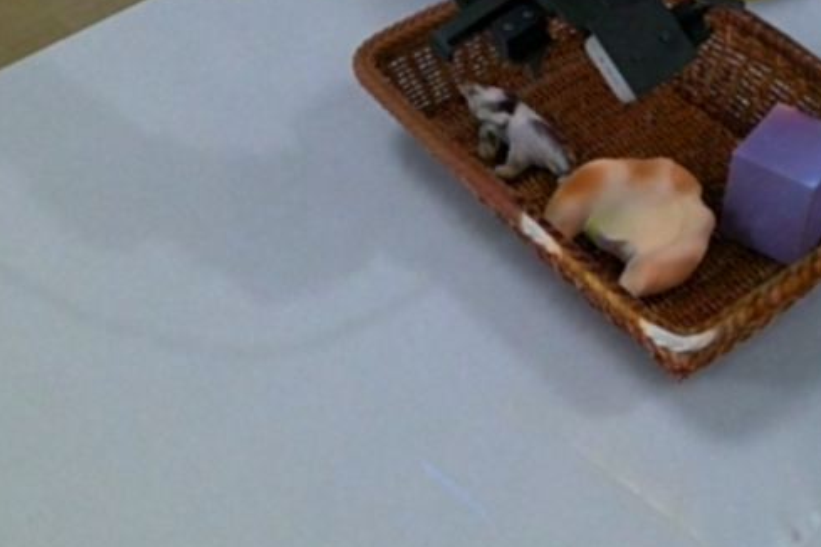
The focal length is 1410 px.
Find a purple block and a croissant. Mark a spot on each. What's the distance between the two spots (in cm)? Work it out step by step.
Purple block: at (761, 205), depth: about 86.9 cm
Croissant: at (606, 202), depth: about 87.4 cm
Gap in the image plane: about 9.5 cm
Depth gap = 87.4 - 86.9 = 0.5 cm
Distance = sqrt(gap in the image plane^2 + depth gap^2) = sqrt(9.5^2 + 0.5^2) = 9.5 cm
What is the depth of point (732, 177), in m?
0.871
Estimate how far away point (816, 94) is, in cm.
93.0
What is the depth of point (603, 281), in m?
0.795
